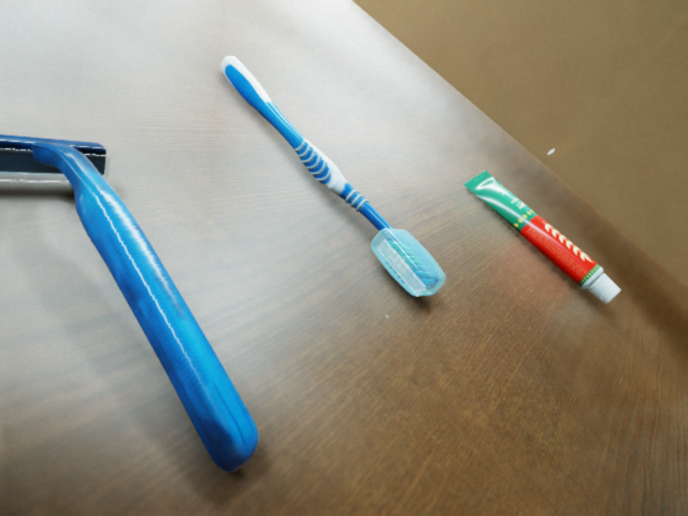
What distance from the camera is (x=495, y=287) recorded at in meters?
0.355

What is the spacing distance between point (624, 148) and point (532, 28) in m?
0.208

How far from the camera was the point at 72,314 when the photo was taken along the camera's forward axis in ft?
0.504

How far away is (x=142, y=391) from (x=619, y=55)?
2.680ft

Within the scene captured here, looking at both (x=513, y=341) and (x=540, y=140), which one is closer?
(x=513, y=341)

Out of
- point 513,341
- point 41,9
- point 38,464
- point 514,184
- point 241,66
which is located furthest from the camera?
point 514,184

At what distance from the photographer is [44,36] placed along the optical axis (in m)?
0.255

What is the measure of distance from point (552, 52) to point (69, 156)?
0.791 meters

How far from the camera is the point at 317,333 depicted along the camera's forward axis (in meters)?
0.212

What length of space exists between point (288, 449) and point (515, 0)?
82.5cm

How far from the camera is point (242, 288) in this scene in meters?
0.205

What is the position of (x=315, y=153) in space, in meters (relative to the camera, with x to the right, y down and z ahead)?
(-0.015, -0.054, 0.309)

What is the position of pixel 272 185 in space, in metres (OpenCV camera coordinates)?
(-0.033, -0.034, 0.279)

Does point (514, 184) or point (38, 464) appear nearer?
point (38, 464)

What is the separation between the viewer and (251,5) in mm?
517

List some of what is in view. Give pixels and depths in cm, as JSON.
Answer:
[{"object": "blue disposable razor", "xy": [101, 214], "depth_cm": 16.0}, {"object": "toothbrush cover", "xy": [430, 278], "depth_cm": 27.0}, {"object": "toothpaste cap", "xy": [602, 286], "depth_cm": 44.9}]

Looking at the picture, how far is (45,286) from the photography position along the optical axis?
0.509ft

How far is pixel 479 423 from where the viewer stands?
0.232 m
